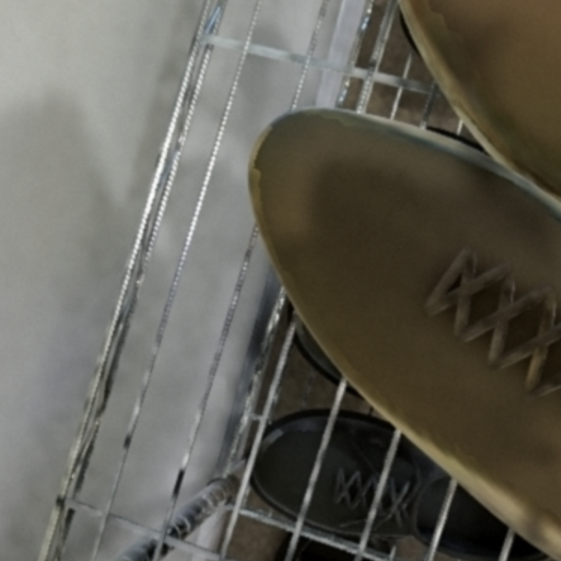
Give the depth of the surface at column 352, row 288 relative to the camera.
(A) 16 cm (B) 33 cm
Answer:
(B)
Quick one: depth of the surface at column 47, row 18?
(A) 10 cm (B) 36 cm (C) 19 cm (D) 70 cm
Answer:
(B)
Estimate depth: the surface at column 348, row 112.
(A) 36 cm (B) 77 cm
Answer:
(A)
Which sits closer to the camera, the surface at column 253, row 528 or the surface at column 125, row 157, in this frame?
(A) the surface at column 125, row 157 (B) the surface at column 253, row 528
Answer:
(A)
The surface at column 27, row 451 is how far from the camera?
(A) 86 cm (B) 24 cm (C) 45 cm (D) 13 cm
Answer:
(C)
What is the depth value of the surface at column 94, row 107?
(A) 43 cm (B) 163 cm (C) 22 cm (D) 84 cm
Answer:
(A)
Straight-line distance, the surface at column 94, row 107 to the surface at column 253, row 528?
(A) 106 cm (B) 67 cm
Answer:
(B)
